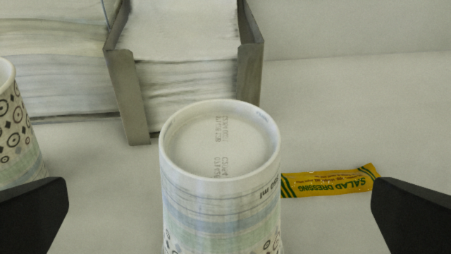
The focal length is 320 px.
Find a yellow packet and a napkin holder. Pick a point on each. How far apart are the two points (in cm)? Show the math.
Yellow packet: pixel (338, 187), depth ≈ 29.1 cm
Napkin holder: pixel (132, 125), depth ≈ 31.9 cm
Offset across the image ≈ 20.6 cm
Depth offset = 31.9 − 29.1 = 2.8 cm
Total distance = √(offset across the image² + depth offset²) = √(20.6² + 2.8²) = 20.8 cm
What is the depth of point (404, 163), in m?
0.317
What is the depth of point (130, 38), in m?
0.316
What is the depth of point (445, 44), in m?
0.492
